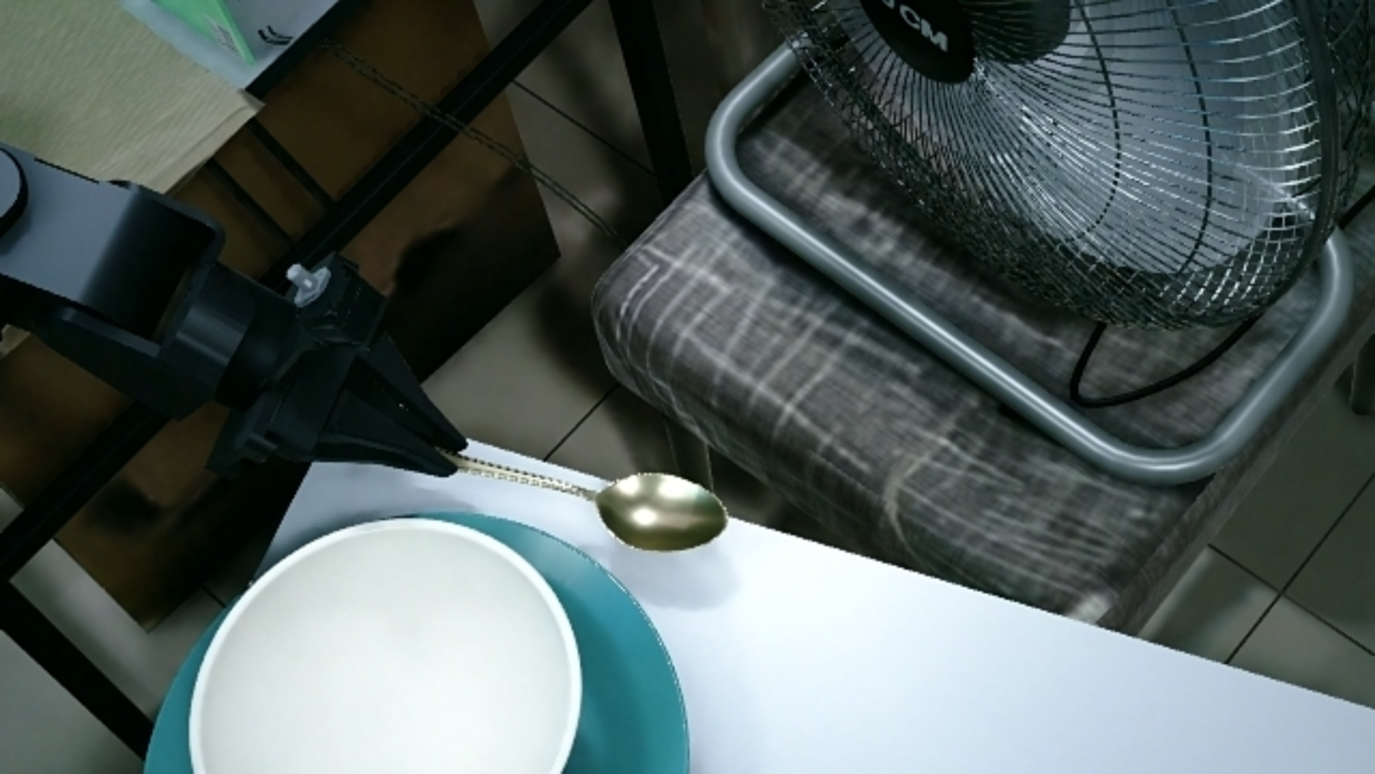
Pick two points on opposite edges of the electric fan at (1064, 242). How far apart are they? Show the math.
Real size: about 37.5 cm
Opposite edges: (780, 242), (1347, 242)
Size in pixels = 1347 - 780 = 567 px
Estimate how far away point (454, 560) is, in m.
0.88
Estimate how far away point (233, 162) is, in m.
1.48
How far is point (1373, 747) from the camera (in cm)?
84.4
